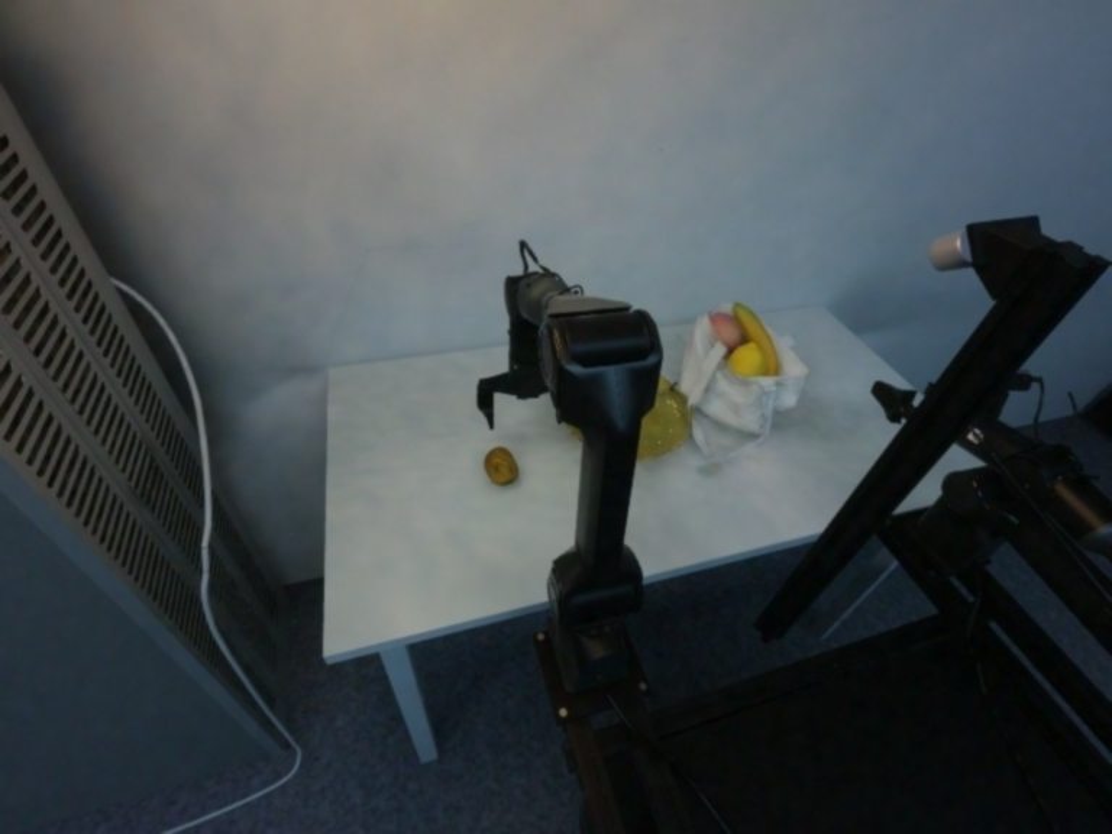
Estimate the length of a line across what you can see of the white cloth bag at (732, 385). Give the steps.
Actual size: about 21.5 cm
Edges: (683, 362), (785, 411)
Size in pixels = sqrt((785 - 683)^2 + (411 - 362)^2) = 113 px
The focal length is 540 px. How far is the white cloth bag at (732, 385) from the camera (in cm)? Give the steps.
Distance = focal length * actual size / size in pixels = 540 * 21.5 / 113 = 102.7 cm
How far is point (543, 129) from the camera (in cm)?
89.0
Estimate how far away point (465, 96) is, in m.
0.823
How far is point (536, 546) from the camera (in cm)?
82.7
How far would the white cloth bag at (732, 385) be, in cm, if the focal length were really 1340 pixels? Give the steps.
Distance = focal length * actual size / size in pixels = 1340 * 21.5 / 113 = 255.0 cm
